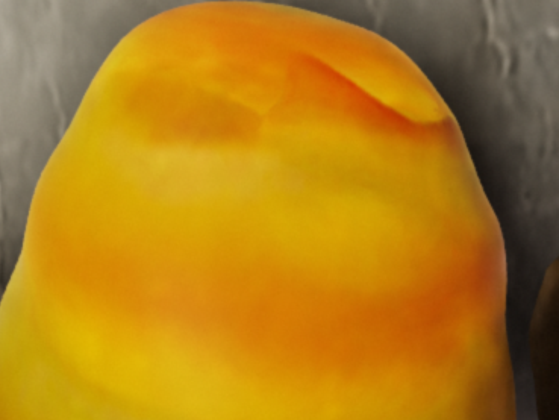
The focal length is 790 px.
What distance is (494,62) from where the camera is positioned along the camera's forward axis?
4.75 inches

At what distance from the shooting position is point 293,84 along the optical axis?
83mm

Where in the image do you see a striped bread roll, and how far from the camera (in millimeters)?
(202, 269), 77 millimeters

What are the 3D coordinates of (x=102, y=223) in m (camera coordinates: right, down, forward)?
(-0.018, 0.001, 0.081)

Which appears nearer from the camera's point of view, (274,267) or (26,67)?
(274,267)

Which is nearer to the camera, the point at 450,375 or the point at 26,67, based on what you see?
the point at 450,375

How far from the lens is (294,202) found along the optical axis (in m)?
0.080

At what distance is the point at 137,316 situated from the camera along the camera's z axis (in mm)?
78

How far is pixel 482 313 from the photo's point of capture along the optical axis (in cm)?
8.6

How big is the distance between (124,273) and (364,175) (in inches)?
1.03

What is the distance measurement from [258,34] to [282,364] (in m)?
0.035

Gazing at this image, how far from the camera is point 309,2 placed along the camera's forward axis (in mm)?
117

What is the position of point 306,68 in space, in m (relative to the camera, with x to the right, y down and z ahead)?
(0.003, -0.015, 0.084)

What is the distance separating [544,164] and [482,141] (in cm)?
1.0

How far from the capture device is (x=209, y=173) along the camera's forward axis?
8.0 centimetres

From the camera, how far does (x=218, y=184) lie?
3.14 inches

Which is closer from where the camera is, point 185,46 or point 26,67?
point 185,46

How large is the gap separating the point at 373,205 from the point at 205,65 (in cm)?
2.3
